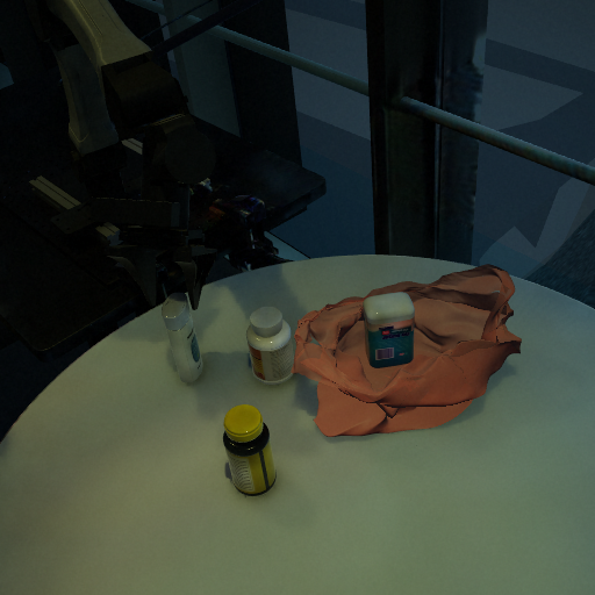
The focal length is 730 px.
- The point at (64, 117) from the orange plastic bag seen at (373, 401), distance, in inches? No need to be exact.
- 46 inches
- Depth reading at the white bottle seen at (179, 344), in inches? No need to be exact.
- 36 inches
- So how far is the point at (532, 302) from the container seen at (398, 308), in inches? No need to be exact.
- 10 inches
